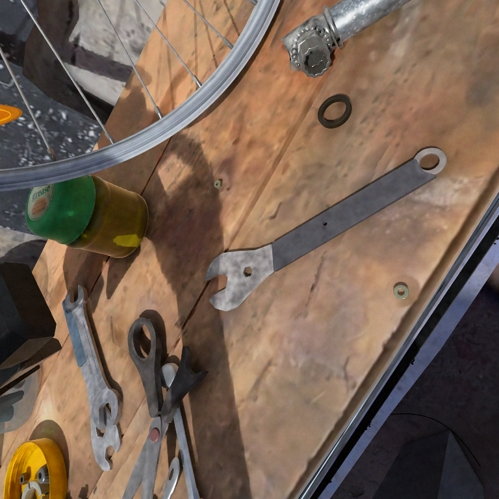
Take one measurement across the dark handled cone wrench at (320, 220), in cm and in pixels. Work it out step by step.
Real size ≈ 17.6 cm
Opposite edges: (226, 282), (432, 148)
Size in pixels = √((432 - 226)² + (282 - 148)²) = 246 px
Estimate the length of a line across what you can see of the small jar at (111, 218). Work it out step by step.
Real size ≈ 6.9 cm
Opposite edges: (100, 253), (122, 188)
Size in pixels = √((122 - 100)² + (253 - 188)²) = 69 px
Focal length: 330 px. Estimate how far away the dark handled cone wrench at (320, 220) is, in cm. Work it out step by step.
Depth = focal length × real size / size in pixels = 330 × 17.6 / 246 = 23.6 cm
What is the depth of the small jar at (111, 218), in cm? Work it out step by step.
Depth = focal length × real size / size in pixels = 330 × 6.9 / 69 = 33.0 cm
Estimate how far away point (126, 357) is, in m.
0.330
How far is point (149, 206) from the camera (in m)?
0.360
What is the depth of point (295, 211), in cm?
26.2
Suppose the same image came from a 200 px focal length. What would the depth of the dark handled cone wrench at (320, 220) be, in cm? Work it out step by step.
Depth = focal length × real size / size in pixels = 200 × 17.6 / 246 = 14.3 cm
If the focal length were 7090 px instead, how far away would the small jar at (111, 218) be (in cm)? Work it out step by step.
Depth = focal length × real size / size in pixels = 7090 × 6.9 / 69 = 709.0 cm
